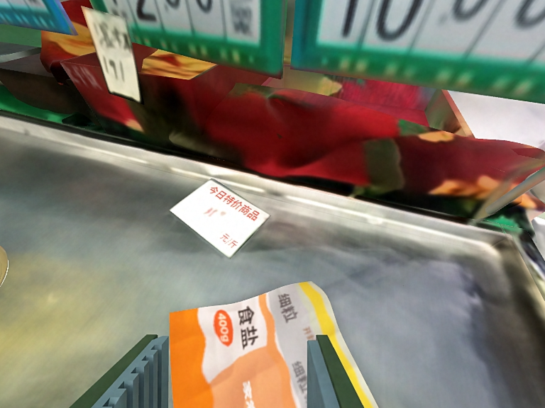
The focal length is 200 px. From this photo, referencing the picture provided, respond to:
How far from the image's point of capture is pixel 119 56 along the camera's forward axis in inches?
9.52

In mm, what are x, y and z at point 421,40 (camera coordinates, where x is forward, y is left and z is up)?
(146, -107, 117)

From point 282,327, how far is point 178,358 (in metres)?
0.098

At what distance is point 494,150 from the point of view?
0.282 meters

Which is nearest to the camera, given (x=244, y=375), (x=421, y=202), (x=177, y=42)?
(x=244, y=375)

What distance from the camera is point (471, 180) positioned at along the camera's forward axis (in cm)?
29.0

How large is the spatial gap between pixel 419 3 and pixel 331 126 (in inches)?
6.10

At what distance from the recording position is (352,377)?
0.180 meters

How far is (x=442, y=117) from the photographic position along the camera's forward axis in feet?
1.510

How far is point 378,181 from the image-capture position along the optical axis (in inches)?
12.24

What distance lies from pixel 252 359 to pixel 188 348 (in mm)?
61

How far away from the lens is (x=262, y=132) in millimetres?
339

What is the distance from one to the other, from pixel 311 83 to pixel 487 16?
0.542m

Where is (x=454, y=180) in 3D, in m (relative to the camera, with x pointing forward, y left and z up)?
(0.292, -0.259, 0.033)

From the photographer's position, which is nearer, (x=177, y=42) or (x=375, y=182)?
(x=177, y=42)

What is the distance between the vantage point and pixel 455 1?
12.9 cm

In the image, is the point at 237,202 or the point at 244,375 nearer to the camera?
the point at 244,375
